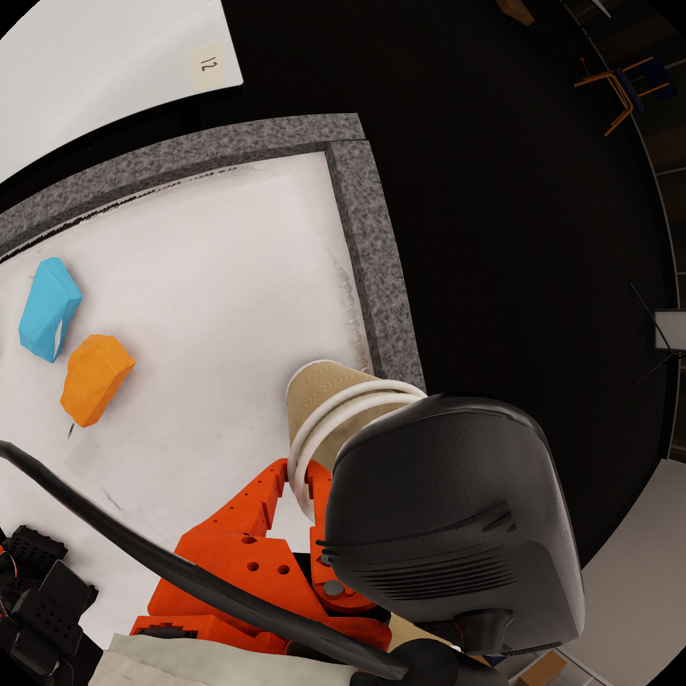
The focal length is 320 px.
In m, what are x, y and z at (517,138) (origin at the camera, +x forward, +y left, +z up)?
(1.230, -0.916, 1.071)

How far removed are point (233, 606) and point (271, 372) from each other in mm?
207

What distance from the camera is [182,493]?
0.669 ft

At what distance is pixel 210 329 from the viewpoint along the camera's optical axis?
206 mm

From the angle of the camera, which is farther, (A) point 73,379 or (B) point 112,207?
(B) point 112,207

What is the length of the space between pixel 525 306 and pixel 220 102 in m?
1.486

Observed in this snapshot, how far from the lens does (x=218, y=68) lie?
185 mm

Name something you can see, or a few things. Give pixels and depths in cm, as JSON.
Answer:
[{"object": "beige paper cup", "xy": [311, 382], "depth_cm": 17.7}, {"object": "orange crumpled paper", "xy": [93, 374], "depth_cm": 14.7}, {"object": "blue crumpled paper", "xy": [46, 321], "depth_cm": 14.1}]

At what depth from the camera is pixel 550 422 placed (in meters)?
1.389

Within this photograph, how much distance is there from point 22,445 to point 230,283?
233mm

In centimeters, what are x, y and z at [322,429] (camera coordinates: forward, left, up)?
(12.1, 0.8, -3.4)

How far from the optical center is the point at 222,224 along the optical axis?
20.3 centimetres

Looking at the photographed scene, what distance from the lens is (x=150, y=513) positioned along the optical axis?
19.5 centimetres

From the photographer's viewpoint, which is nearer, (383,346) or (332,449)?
(332,449)

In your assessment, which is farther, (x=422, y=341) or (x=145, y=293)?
(x=422, y=341)

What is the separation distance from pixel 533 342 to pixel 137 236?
1521 mm

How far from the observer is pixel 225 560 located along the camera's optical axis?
0.066 metres

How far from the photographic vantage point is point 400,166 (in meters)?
1.025
